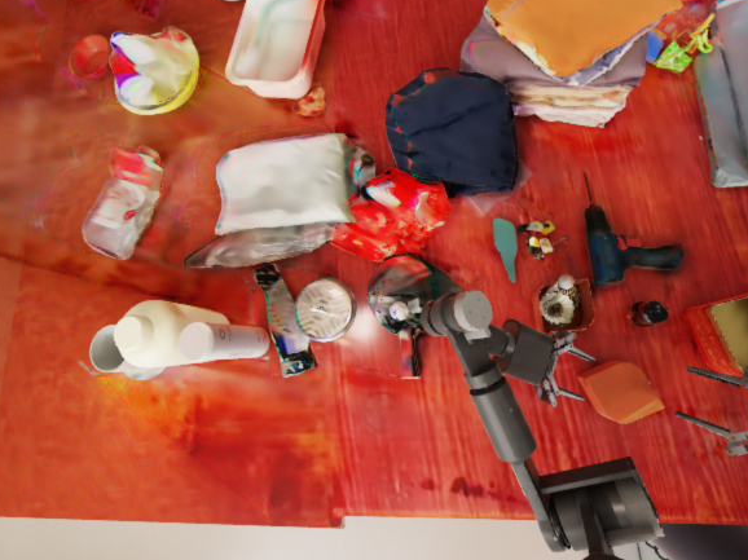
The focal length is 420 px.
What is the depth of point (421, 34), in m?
1.084
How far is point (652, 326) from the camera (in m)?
0.822
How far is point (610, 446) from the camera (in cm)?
78.9
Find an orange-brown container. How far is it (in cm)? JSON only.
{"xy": [627, 400], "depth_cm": 74.8}
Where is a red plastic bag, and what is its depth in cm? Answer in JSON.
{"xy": [416, 206], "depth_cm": 89.4}
